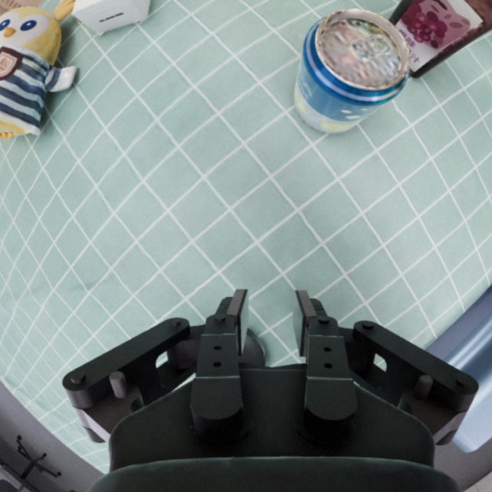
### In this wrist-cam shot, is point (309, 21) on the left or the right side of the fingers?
Right.

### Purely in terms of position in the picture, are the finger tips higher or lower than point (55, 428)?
Higher.

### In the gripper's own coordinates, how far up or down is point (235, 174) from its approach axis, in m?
0.081 m up.

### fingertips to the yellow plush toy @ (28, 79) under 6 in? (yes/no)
No.

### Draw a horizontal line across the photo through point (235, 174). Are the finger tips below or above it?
Below.

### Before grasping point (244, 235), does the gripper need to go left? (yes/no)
Yes.

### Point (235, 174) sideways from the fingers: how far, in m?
0.031 m to the left.

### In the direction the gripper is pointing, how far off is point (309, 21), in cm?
About 10.3 cm.

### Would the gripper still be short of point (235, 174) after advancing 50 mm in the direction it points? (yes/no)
Yes.

